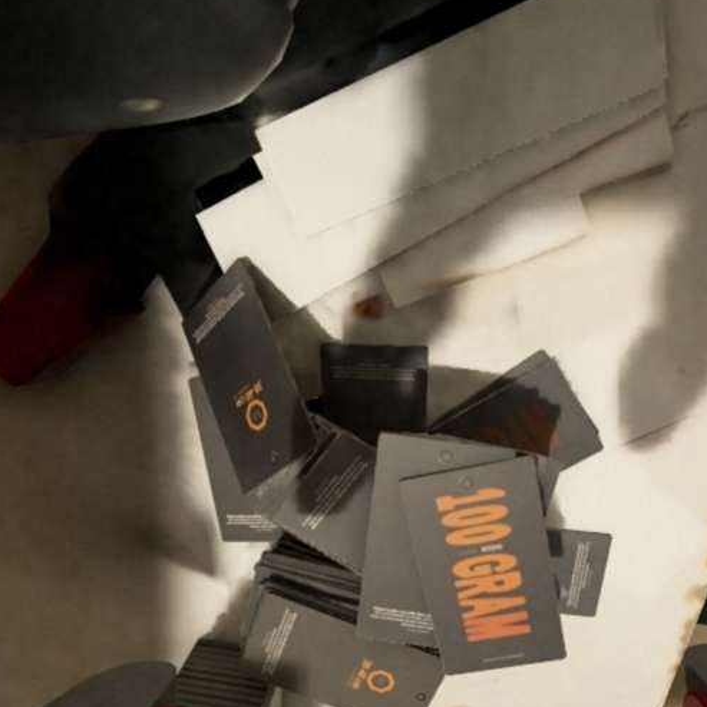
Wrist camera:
Would you say the white papers at 420,190 lies more than 100 millimeters from where the camera is?
yes
I want to know how far the surface at 697,257 is from the camera. Answer in millimetres. Just the number.
167
Do you think the dark grey card at 488,577 or the surface at 701,704 is closer to the camera?
surface at 701,704
Which sits closer to the camera, the surface at 139,674 or the surface at 55,169, in this frame?
surface at 139,674
Which is the more distant of the surface at 607,172 and the surface at 230,222?
surface at 230,222
Give me the depth of the surface at 684,496. Answer in millimetres. Just the number.
182
Next, the distance between the surface at 230,222 and the white papers at 420,190. Answer in millimetres. Just the number.
81
